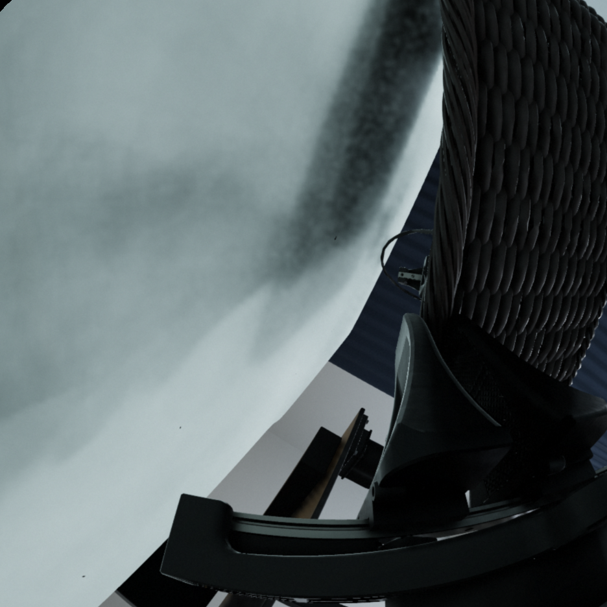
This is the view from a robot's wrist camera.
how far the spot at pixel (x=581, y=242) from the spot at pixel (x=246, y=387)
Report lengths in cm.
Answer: 19.5
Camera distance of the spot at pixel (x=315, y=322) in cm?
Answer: 27.3
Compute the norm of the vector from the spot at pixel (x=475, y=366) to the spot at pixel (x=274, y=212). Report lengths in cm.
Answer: 8.8
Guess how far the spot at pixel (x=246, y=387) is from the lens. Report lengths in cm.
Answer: 17.8
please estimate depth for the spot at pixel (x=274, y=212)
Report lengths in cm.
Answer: 10.4
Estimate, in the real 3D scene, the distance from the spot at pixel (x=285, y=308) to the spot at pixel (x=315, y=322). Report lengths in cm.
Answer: 10.5
